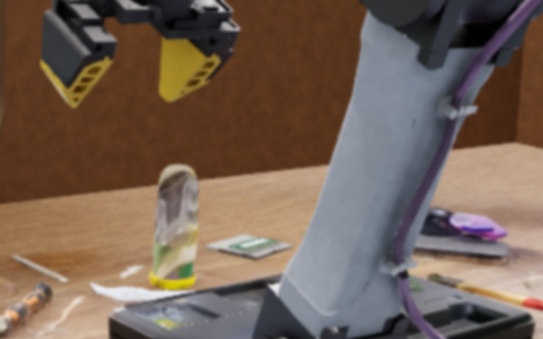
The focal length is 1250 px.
When the clear cylindrical container at (168, 266) and the spot at (290, 104) are compared by camera distance, the farther is the spot at (290, 104).
In this image, the depth of the wooden brush at (472, 288) is roughly one hundred thirty-seven centimetres.
The distance from the camera to the spot at (134, 48) is one hundred seventy-four centimetres.
The spot at (263, 75) and the wooden brush at (472, 288) sit about sixty-four centimetres from each other.
Looking through the camera, the black rectangular slab at (490, 252) is about one hundred forty-nine centimetres away.
Along the depth axis, the spot at (481, 282) lies beyond the spot at (147, 311) by twenty-five centimetres.
